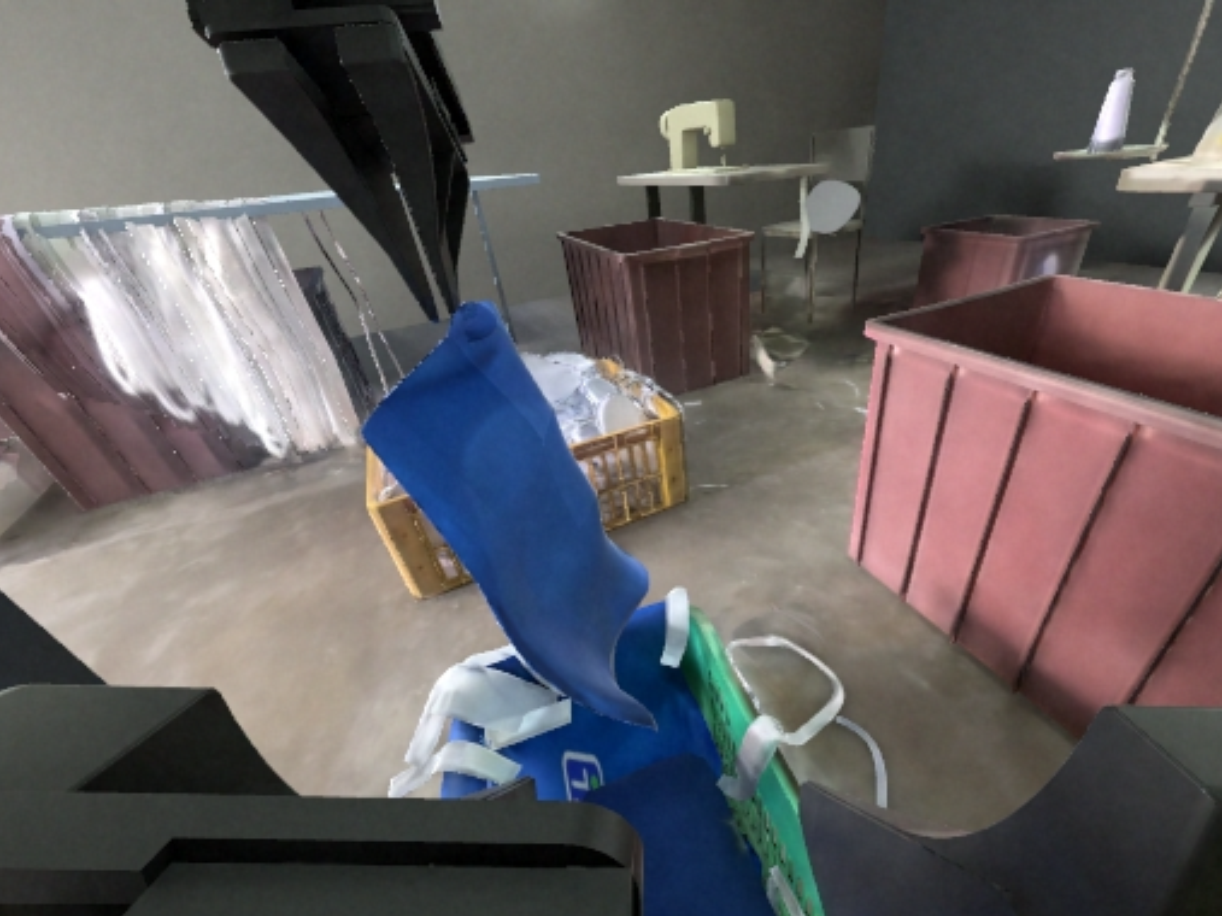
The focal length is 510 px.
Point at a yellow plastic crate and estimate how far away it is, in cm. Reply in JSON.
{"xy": [671, 471], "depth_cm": 133.1}
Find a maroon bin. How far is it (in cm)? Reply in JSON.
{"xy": [671, 333], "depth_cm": 188.2}
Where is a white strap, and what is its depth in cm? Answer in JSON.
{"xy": [806, 734], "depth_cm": 73.9}
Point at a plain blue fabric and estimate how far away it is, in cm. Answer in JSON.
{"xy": [562, 555], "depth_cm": 36.6}
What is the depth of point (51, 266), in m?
1.07
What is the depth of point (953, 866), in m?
0.07
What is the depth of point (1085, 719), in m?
0.75
